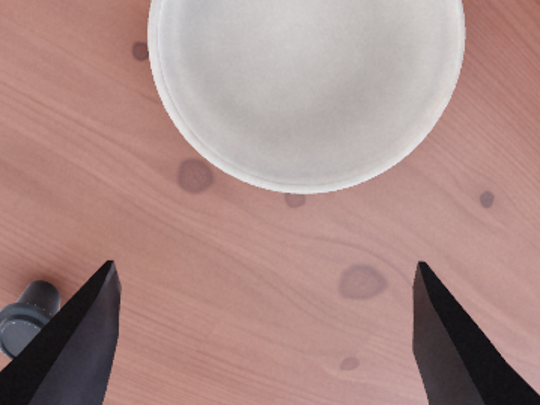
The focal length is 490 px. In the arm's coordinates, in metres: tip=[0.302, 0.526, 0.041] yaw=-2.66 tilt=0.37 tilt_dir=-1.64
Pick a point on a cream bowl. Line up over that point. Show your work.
Cream bowl: at (324, 83)
Where the gripper would land: (227, 150)
Error right in the image ≈ 0.045 m
Error up in the image ≈ 0.033 m
Image right, in the arm's axes = (cos(yaw), sin(yaw)) = (cos(-2.66), sin(-2.66)) = (-0.886, -0.463)
Image up, in the arm's axes = (-sin(yaw), cos(yaw)) = (0.463, -0.886)
Move = error right × image right + error up × image up = 0.045 × (-0.886, -0.463) + 0.033 × (0.463, -0.886) = (-0.025, -0.050) m
New position = tip + move = (0.302, 0.526) + (-0.025, -0.050) = (0.277, 0.476) m
Distance to move = √((-0.025)² + (-0.050)²) = 0.056 m
Lined up before moving (within 0.02 m)? 0.056 ≥ 0.02, so no
